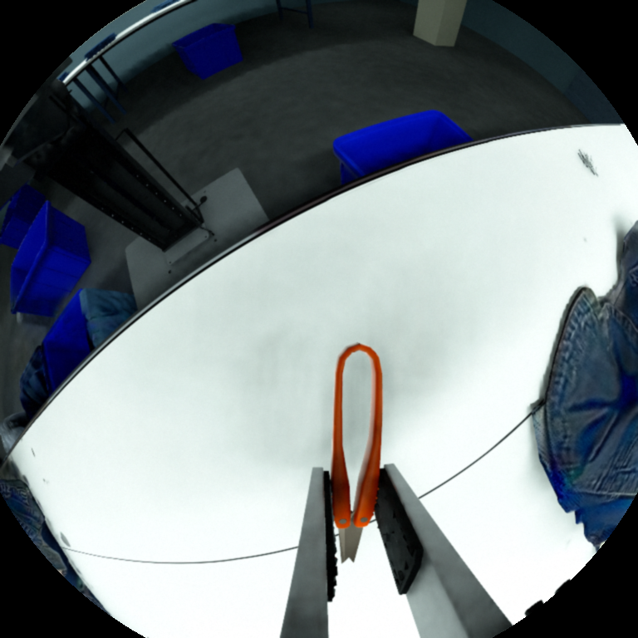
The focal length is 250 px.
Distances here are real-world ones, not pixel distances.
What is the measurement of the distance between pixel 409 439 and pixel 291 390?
6.3 centimetres

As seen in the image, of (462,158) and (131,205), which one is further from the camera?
(131,205)

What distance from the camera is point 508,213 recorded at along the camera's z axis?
117 mm

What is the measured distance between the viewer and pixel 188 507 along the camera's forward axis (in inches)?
4.22

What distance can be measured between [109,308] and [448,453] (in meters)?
1.060

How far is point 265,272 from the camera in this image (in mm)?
122

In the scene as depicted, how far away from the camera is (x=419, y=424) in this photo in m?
0.106

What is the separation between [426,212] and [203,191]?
2.869 feet

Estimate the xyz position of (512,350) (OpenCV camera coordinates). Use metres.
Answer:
(0.105, 0.017, 0.107)

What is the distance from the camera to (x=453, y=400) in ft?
0.349

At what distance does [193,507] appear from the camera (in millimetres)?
107

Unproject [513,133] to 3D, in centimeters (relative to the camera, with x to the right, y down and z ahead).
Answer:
(16.8, -16.0, 12.6)

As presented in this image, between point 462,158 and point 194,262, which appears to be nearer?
point 462,158

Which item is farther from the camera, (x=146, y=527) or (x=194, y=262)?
(x=194, y=262)

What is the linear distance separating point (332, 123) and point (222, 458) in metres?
1.563

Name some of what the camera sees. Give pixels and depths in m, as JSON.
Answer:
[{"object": "orange handled thread snips", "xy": [366, 487], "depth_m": 0.074}, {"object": "blue crate", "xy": [54, 241], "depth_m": 0.803}]

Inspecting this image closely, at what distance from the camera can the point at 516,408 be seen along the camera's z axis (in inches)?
4.01

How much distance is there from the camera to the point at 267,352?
0.116 metres
